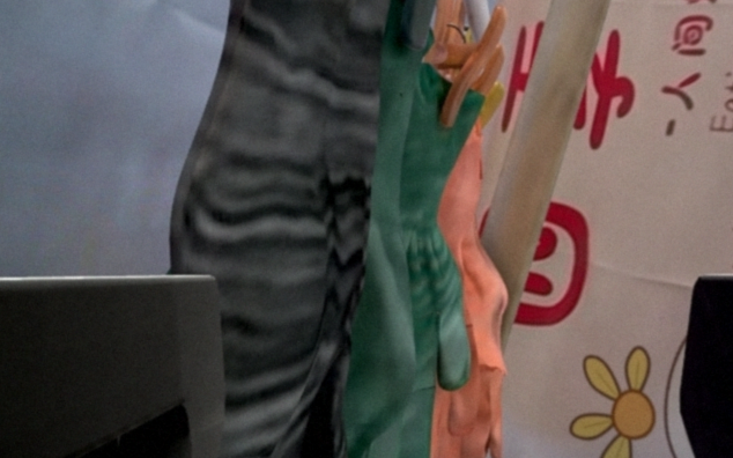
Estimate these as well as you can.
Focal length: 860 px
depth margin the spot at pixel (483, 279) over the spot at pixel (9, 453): 406 mm
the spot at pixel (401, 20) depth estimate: 225 mm
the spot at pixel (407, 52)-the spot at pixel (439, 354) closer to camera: the spot at pixel (407, 52)
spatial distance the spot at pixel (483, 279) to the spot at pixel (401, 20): 239 mm
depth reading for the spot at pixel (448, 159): 341 mm
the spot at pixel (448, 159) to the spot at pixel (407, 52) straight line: 109 mm
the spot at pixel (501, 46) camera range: 369 mm
